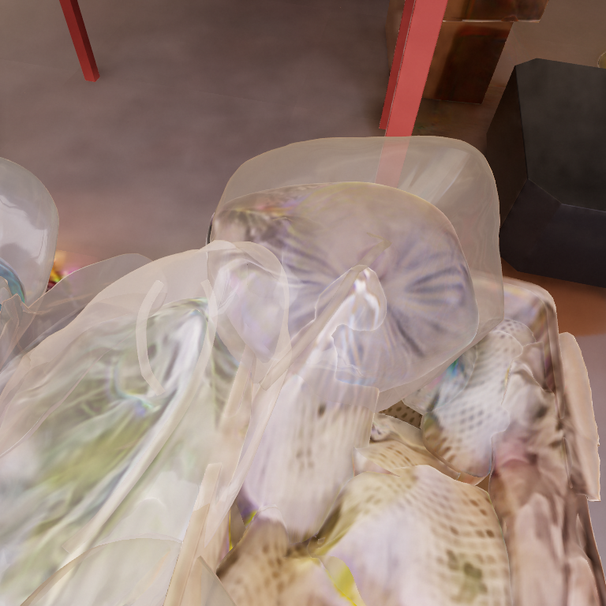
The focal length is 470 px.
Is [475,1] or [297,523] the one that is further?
[475,1]

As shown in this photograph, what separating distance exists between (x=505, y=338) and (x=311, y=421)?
0.320m

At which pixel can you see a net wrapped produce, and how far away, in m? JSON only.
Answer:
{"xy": [421, 517], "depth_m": 0.526}

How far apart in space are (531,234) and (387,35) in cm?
118.3

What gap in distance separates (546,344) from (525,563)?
291 mm

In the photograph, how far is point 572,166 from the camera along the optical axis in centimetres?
101.2

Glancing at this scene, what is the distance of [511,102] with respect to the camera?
122.0 cm

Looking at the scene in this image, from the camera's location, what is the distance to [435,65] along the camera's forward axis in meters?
1.499

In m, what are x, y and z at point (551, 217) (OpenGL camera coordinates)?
(0.509, 0.176, -0.971)

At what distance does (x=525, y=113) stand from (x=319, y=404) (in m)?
0.951

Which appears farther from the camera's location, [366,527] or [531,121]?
[531,121]

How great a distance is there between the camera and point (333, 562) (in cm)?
54.1

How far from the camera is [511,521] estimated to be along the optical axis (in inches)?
20.69

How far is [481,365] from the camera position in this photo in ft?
2.211

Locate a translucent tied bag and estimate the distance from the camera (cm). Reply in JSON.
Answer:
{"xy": [349, 239], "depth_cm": 51.0}

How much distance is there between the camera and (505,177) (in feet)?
3.742

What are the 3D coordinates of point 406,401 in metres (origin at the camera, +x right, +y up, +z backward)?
(0.157, -0.149, -0.718)

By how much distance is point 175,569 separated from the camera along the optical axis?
438mm

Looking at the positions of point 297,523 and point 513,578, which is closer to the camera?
point 513,578
